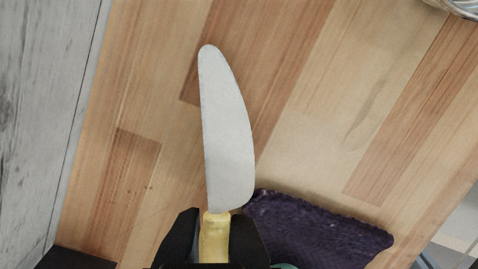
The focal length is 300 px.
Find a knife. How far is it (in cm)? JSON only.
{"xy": [213, 80], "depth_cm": 13.3}
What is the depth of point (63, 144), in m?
0.17
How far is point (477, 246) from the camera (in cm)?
85.9
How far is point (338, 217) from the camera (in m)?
0.20
